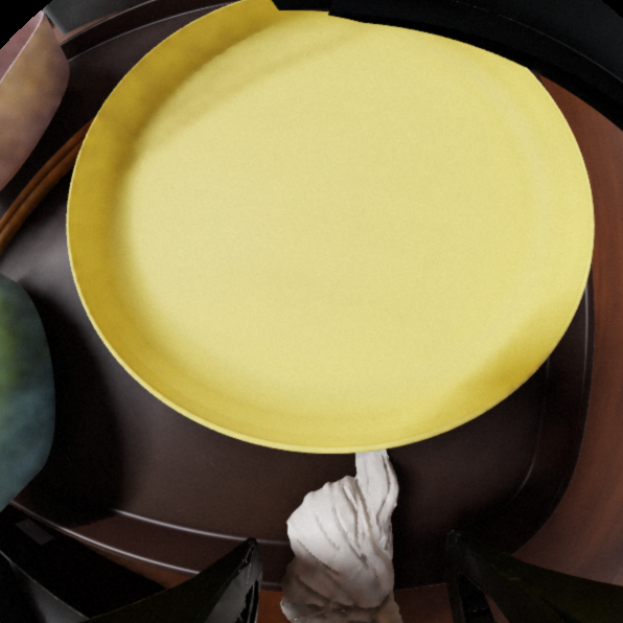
<question>At what distance from the camera does the crumpled white tissue at (338,585) appear?
[1] 0.061 m
[2] 0.041 m</question>
<answer>1</answer>
<question>Ranking the light blue bowl at (0,342) and the spot at (501,113) by distance from the camera, which comes out farther?
[1] the spot at (501,113)
[2] the light blue bowl at (0,342)</question>
<answer>1</answer>
<question>Determine whether the yellow plate at (391,247) is located at a distance greater than 0.066 m from the camera.
[1] No
[2] Yes</question>
<answer>2</answer>
<question>For this image, is the camera closer to the spot at (292,225) or not, when compared with the spot at (516,376)?
[1] Yes
[2] No</question>
<answer>2</answer>
